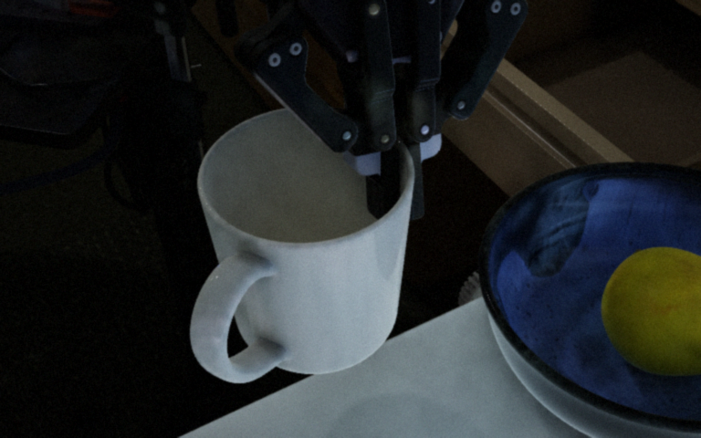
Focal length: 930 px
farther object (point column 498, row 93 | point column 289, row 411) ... point column 498, row 93
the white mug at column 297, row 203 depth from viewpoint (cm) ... 46.1
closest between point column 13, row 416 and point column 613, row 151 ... point column 613, row 151
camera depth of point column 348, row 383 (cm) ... 50.1
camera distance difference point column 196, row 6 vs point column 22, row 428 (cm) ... 70.2
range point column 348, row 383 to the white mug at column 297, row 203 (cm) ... 10.8
